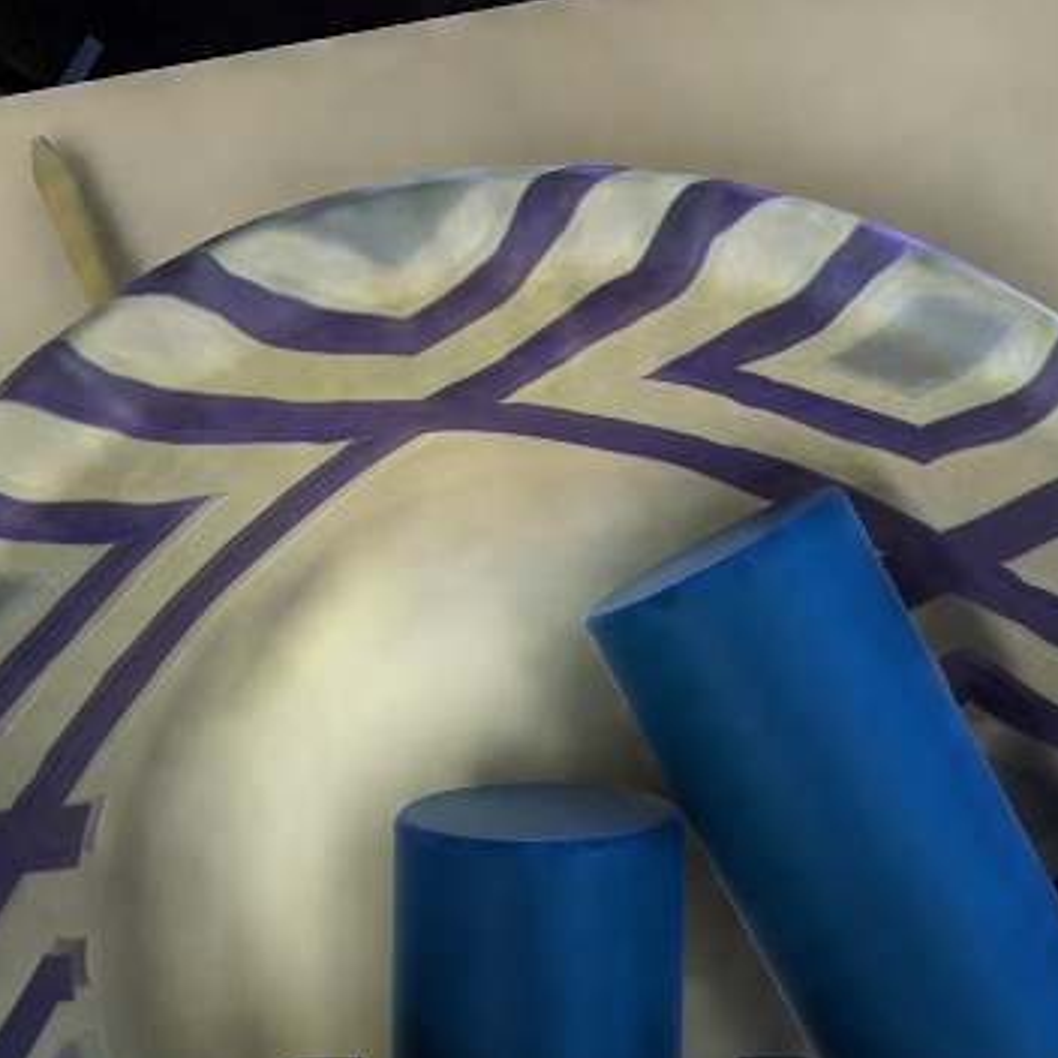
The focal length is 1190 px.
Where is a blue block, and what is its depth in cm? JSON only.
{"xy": [512, 1056], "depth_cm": 10.5}
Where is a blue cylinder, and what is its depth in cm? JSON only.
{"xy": [828, 671], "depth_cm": 10.6}
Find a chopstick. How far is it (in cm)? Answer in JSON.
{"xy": [76, 238], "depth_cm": 15.1}
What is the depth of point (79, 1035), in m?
0.12
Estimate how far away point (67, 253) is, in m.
0.15
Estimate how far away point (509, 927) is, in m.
0.10
